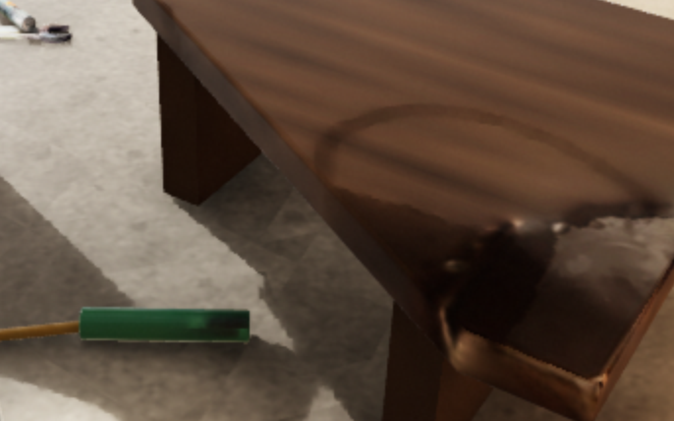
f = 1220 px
**Question:** If I drew a straight line from the screwdriver seen at <111, 317> to the low wooden seat seen at <590, 162>, how long would it be? Reply in plain English.
**Answer:** Around 11.7 in.

**Question:** Distance of the point at <380, 77> from camera < 40 in?
**Answer:** yes

**Question:** Any idea how far the point at <594, 36> is from the point at <388, 156>? Reply in plain English.
**Answer:** 7.3 in

